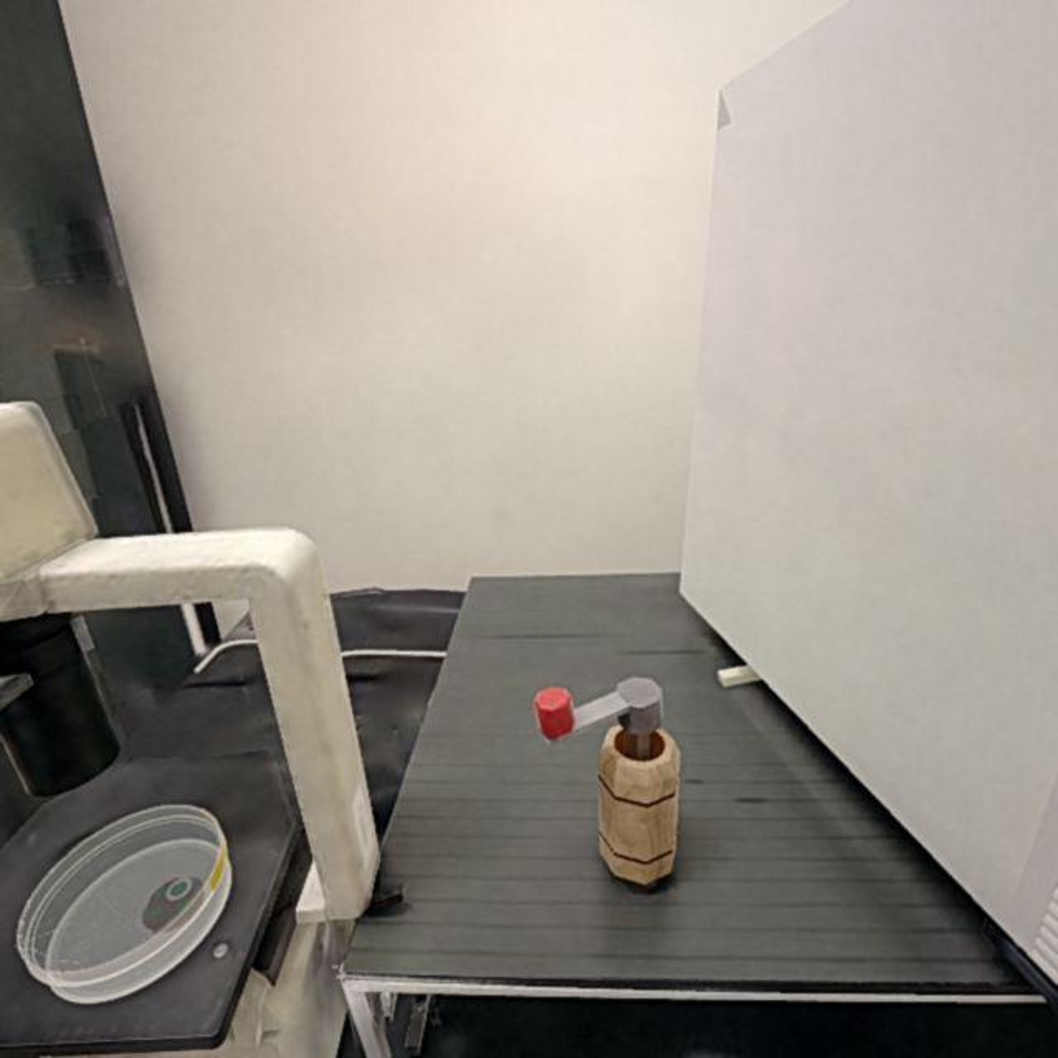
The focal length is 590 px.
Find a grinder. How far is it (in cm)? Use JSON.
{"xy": [625, 840], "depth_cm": 33.8}
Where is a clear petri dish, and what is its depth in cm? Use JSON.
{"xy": [109, 987], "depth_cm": 29.1}
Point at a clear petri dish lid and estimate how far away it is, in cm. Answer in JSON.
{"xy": [131, 865], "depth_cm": 33.1}
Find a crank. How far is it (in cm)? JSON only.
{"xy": [633, 693], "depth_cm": 32.1}
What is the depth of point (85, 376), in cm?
100.1
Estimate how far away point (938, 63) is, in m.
0.28
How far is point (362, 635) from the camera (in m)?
0.98
